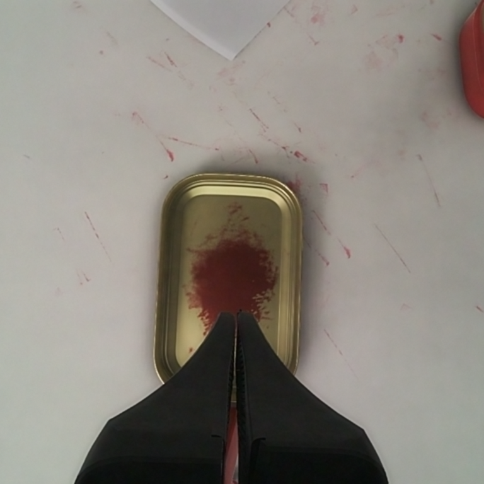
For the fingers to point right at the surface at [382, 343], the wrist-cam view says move down.
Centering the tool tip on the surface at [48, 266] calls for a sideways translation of 11.8 cm to the left.
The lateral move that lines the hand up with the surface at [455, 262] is 14.0 cm to the right.
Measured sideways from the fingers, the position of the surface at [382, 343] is 9.1 cm to the right.
